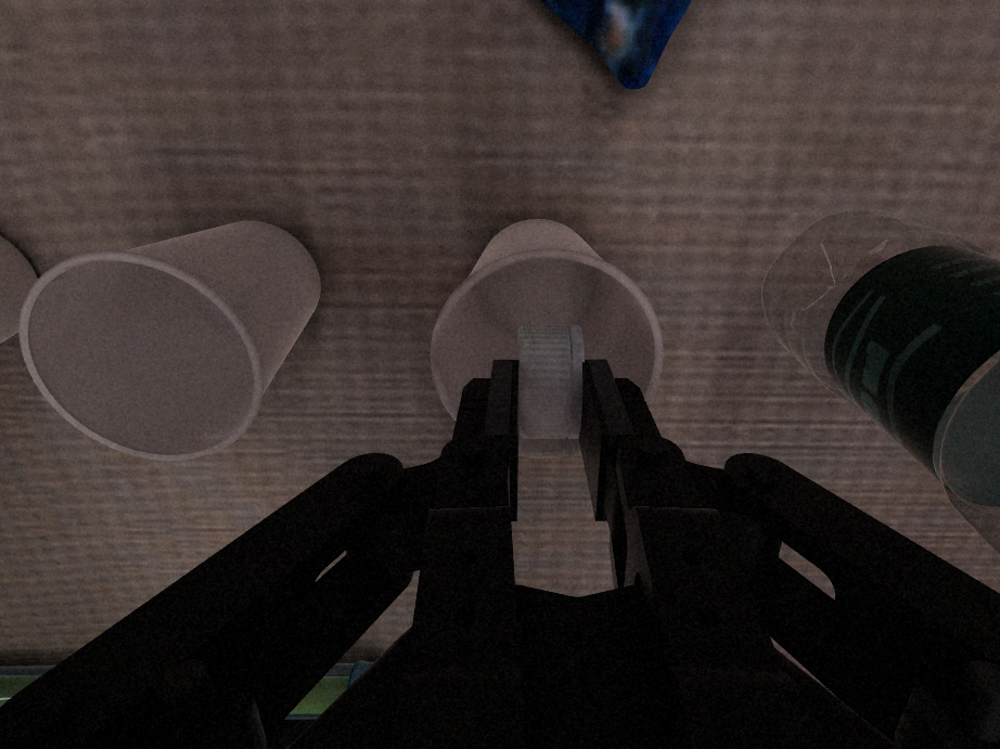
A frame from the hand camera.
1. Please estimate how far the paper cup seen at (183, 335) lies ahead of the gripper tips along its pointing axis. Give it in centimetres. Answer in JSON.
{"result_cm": 7.6}
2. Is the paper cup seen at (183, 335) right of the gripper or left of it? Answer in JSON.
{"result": "left"}
